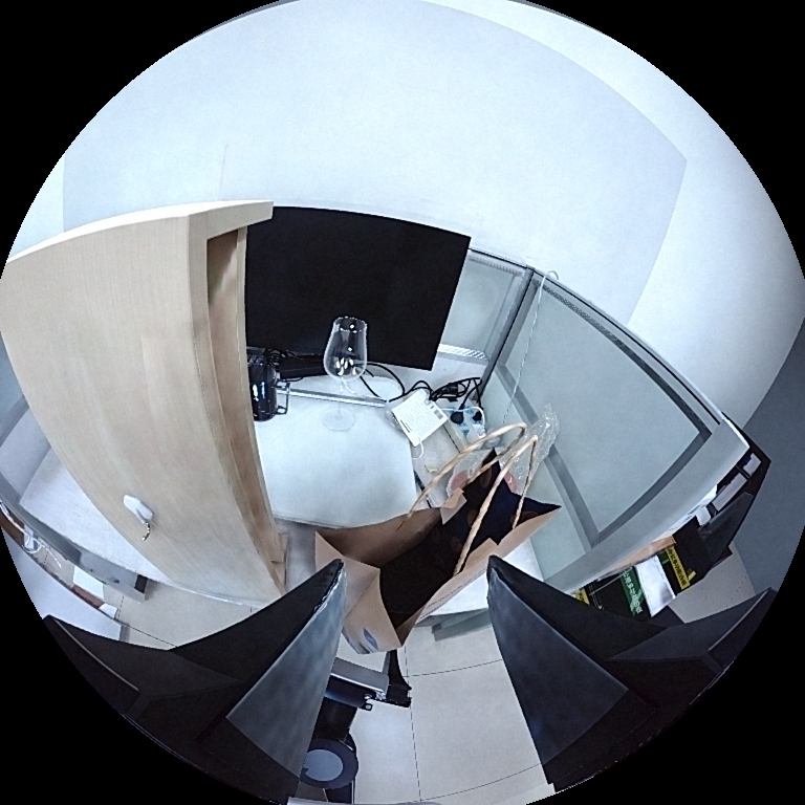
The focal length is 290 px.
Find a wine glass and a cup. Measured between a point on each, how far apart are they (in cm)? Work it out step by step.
Wine glass: at (352, 343), depth ≈ 47.2 cm
Cup: at (265, 396), depth ≈ 51.8 cm
Offset in the image plane ≈ 20.1 cm
Depth offset = 51.8 - 47.2 = 4.6 cm
Distance = √(offset in the image plane² + depth offset²) = √(20.1² + 4.6²) = 20.6 cm
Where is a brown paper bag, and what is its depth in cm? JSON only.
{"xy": [455, 543], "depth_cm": 37.8}
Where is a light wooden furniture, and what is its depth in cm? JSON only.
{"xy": [88, 364], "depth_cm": 8.7}
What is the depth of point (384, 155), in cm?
47.7
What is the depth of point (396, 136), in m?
0.448
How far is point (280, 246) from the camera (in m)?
0.479
